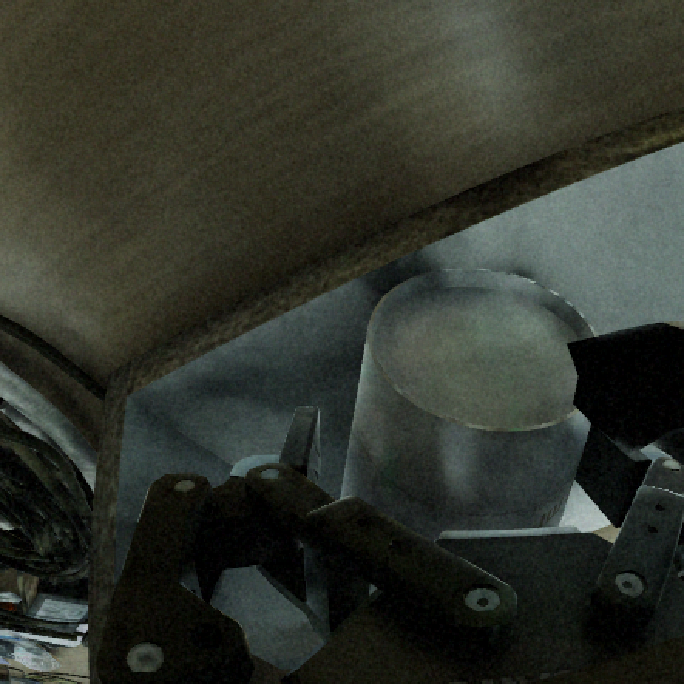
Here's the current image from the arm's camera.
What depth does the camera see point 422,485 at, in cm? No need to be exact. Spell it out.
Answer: Twelve centimetres
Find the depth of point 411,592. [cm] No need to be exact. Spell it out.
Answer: Seven centimetres
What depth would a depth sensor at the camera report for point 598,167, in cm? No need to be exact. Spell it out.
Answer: Twelve centimetres
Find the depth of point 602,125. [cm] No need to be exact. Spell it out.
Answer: Thirteen centimetres
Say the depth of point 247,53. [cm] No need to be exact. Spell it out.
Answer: Eleven centimetres
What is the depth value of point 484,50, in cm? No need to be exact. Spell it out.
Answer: Eleven centimetres
